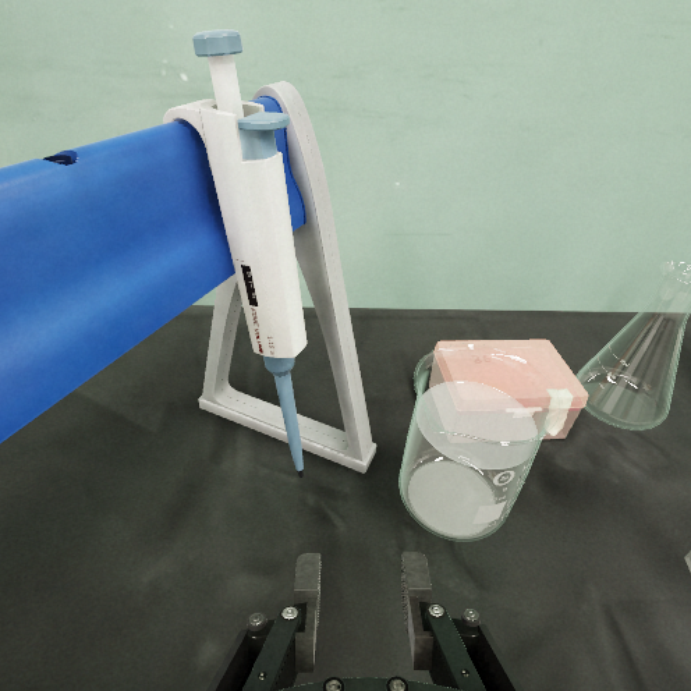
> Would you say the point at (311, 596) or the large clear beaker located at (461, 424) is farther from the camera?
large clear beaker located at (461, 424)
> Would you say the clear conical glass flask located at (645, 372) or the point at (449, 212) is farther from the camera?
point at (449, 212)
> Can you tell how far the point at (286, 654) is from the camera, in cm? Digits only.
13.1
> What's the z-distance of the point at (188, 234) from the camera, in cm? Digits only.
20.4
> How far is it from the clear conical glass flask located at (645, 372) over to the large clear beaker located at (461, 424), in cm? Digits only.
20.5
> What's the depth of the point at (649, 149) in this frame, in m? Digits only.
0.770
